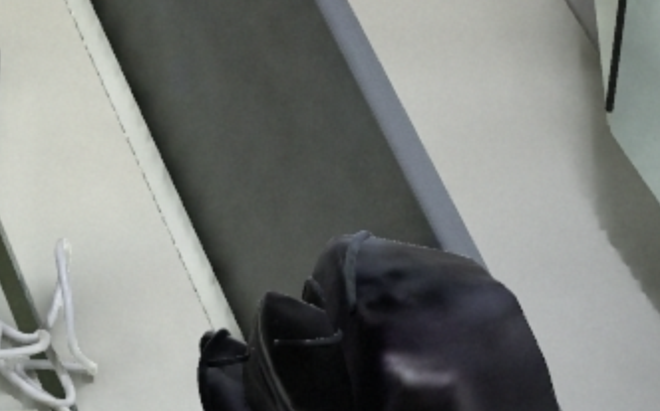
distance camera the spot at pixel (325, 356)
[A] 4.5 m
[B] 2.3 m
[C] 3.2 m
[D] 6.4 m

[C]

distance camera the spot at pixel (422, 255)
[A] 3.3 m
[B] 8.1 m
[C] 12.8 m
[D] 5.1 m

[A]

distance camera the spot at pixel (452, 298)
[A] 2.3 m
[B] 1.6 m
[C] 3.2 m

[C]

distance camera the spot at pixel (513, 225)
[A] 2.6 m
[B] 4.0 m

[B]

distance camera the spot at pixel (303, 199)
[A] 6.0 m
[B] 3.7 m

[B]

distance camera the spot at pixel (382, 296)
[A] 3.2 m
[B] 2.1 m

[A]

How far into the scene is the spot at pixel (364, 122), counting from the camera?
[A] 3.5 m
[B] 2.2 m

[A]

